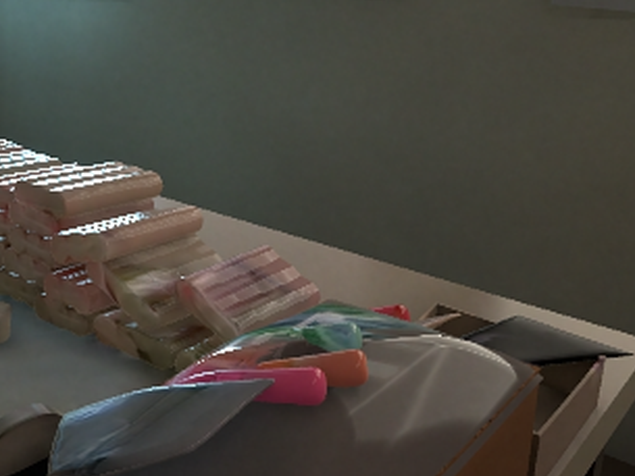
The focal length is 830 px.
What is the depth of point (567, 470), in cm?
78.9
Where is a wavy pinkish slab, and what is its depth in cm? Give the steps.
Pixel: (132, 229)
Edges: (52, 254), (201, 216)
Apparent size = √((201 − 52)² + (254 − 216)²) = 154 px
Real size ≈ 18.6 cm
Depth = focal length × real size ÷ apparent size = 830 × 18.6 ÷ 154 = 100.2 cm
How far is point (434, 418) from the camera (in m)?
0.56
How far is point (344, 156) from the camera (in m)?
2.48
